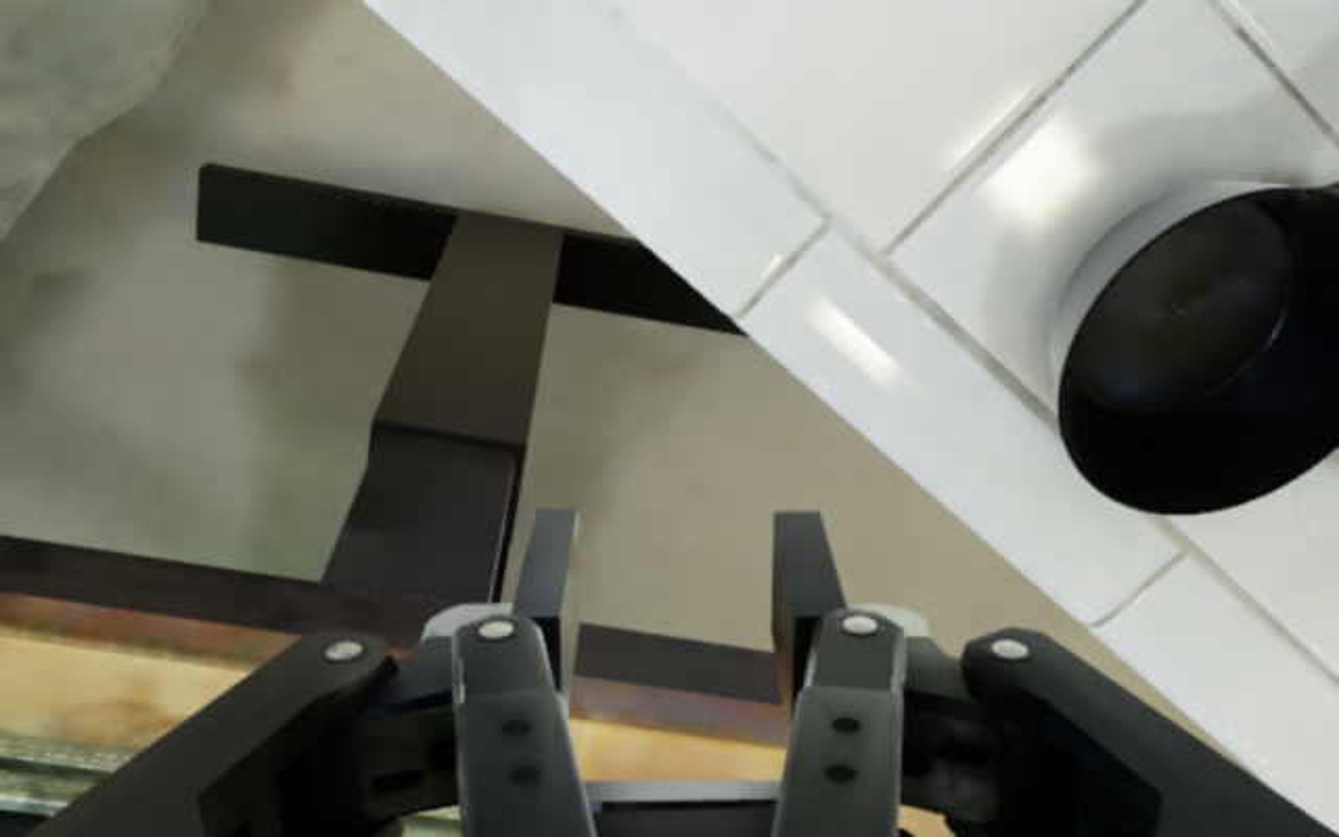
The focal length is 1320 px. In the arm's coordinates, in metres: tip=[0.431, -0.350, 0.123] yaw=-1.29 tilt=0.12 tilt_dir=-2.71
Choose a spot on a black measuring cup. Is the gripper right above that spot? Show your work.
Black measuring cup: at (1250, 277)
Going straight down, the gripper lands at: (662, 259)
Offset right in the picture ~ 0.161 m
Offset up in the picture ~ -0.005 m
Picture right, in the arm's axes = (cos(yaw), sin(yaw)) = (cos(-1.29), sin(-1.29)) = (0.277, -0.961)
Picture up, in the arm's axes = (-sin(yaw), cos(yaw)) = (0.961, 0.277)
Move = offset right * picture right + offset up * picture up = 0.161 * (0.277, -0.961) + (-0.005) * (0.961, 0.277) = (0.040, -0.156) m
New position = tip + move = (0.431, -0.350) + (0.040, -0.156) = (0.471, -0.506) m
Length of the move = sqrt(0.040**2 + (-0.156)**2) = 0.161 m
Lined up (within 0.02 m)? 0.161 >= 0.02, so no
